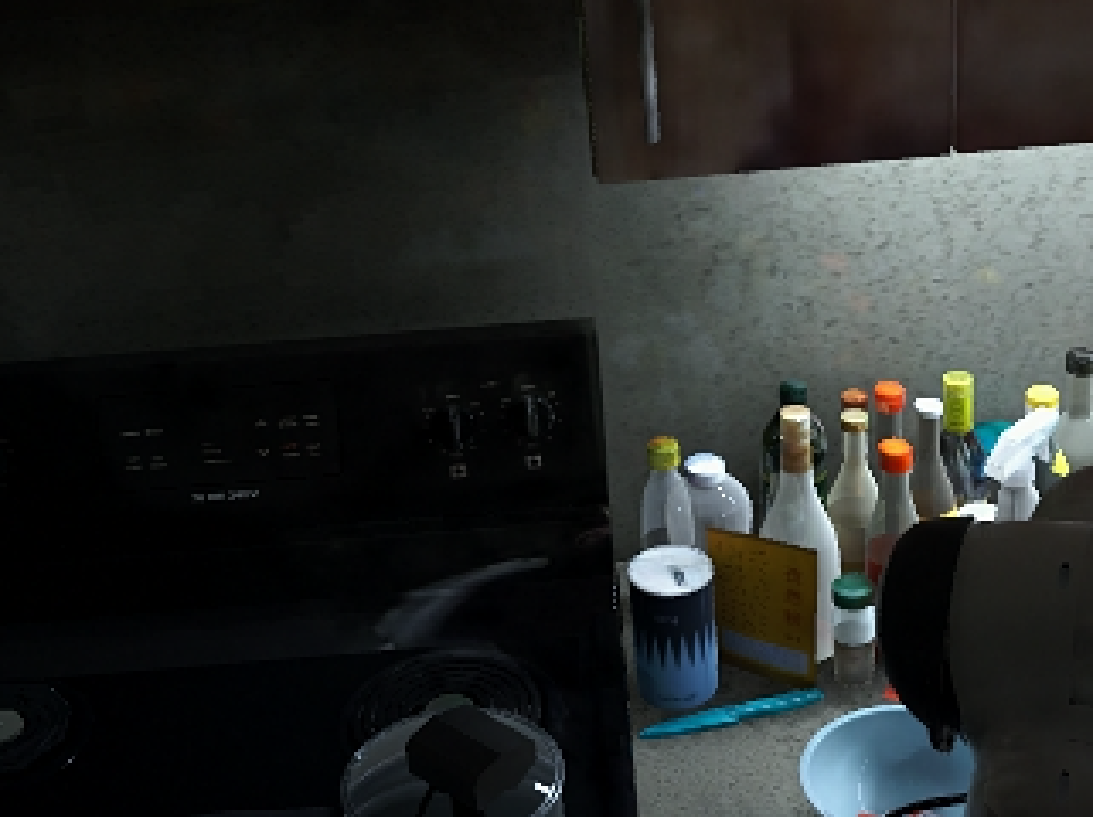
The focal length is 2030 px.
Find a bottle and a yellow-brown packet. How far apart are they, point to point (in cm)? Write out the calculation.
Bottle: at (733, 512), depth ≈ 200.1 cm
Yellow-brown packet: at (757, 580), depth ≈ 198.9 cm
Gap across the image ≈ 6.9 cm
Depth gap = 200.1 - 198.9 = 1.2 cm
Total distance = √(gap across the image² + depth gap²) = √(6.9² + 1.2²) = 7.0 cm
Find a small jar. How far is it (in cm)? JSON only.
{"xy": [849, 641], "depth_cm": 198.9}
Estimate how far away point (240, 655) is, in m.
2.05
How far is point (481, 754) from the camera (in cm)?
129.0
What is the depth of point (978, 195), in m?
2.06
